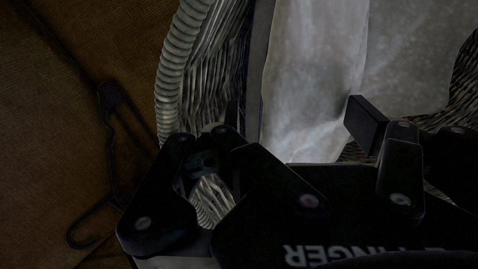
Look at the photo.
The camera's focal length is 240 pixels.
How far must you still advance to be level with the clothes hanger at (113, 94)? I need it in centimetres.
24.9 centimetres

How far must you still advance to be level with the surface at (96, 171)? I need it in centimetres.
17.2 centimetres

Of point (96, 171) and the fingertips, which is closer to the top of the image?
the fingertips

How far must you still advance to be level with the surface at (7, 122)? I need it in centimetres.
13.5 centimetres

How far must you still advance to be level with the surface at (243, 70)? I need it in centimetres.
4.2 centimetres

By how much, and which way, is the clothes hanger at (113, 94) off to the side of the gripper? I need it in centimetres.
26.7 centimetres to the left

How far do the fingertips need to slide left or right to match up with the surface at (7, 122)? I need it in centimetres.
37.2 centimetres to the left

